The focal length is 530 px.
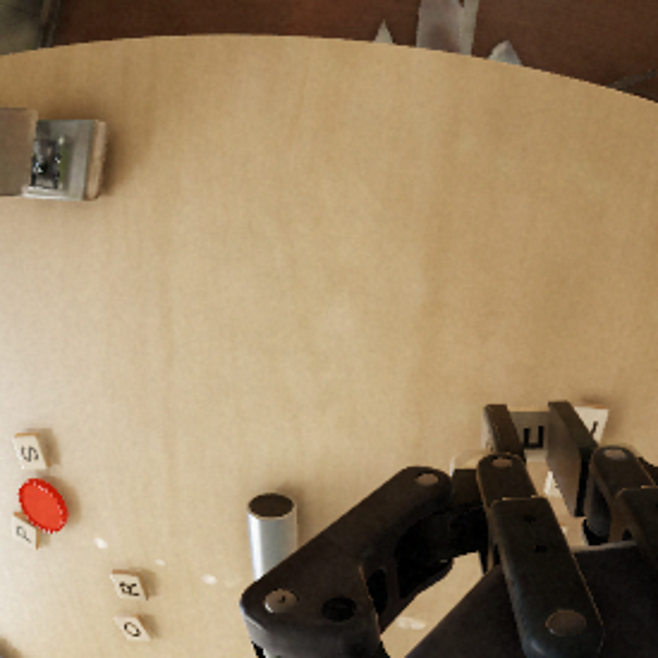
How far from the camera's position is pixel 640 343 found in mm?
186

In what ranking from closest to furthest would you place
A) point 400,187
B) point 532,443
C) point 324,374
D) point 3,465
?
1. point 532,443
2. point 400,187
3. point 324,374
4. point 3,465

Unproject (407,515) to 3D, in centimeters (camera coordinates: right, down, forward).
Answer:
(1.6, 3.8, 10.3)

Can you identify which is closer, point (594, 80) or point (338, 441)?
point (338, 441)

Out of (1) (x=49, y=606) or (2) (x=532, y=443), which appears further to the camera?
(1) (x=49, y=606)

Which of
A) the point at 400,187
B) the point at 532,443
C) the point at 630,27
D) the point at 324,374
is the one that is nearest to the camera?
the point at 532,443

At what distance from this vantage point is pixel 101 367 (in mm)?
221

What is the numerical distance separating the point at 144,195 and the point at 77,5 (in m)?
1.028

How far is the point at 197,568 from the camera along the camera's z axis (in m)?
0.244

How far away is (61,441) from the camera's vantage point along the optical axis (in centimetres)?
23.5

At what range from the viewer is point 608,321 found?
186 mm

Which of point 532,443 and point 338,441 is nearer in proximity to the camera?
point 532,443

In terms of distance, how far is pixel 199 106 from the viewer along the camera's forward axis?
187 mm

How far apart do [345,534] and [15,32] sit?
1132 mm

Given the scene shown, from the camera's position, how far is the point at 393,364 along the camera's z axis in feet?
0.664

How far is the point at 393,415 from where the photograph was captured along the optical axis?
0.208 m

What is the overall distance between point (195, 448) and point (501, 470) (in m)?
0.151

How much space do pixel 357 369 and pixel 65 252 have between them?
0.446 ft

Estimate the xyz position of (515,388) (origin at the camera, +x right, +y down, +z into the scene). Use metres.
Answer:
(0.074, 0.024, 0.198)

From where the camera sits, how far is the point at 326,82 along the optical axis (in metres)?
0.179

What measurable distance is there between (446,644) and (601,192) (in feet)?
0.553

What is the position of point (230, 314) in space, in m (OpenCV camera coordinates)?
(-0.039, -0.006, 0.206)

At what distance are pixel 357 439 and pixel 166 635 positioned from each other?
18.0cm
